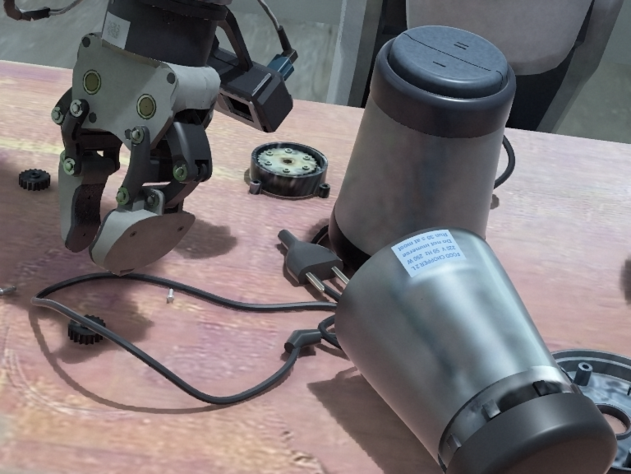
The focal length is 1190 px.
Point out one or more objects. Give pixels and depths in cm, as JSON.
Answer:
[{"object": "black gearbox", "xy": [299, 170], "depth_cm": 84.6}, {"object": "dark grey power plug", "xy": [305, 254], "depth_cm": 75.2}]

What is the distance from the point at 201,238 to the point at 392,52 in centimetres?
18.0

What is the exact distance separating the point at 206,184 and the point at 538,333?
32.2cm

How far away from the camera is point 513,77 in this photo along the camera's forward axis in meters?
0.713

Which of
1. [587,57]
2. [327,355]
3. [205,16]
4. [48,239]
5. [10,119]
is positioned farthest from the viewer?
[587,57]

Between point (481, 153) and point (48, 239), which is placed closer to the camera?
point (481, 153)

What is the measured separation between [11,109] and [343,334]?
40.1cm

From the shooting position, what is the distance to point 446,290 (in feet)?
1.956

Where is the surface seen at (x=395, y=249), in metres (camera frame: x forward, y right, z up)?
(0.618, 0.041, -0.007)

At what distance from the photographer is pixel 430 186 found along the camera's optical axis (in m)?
0.713

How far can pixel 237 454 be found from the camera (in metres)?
0.606

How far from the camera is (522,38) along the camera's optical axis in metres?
0.998

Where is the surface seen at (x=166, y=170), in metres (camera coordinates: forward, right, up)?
(0.625, -0.078, 0.035)

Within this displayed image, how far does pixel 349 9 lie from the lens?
3.531 ft

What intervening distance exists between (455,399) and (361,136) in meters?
0.223

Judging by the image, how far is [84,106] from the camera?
62.6 cm

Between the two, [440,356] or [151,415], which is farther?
[151,415]

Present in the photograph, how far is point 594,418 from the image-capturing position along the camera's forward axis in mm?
549
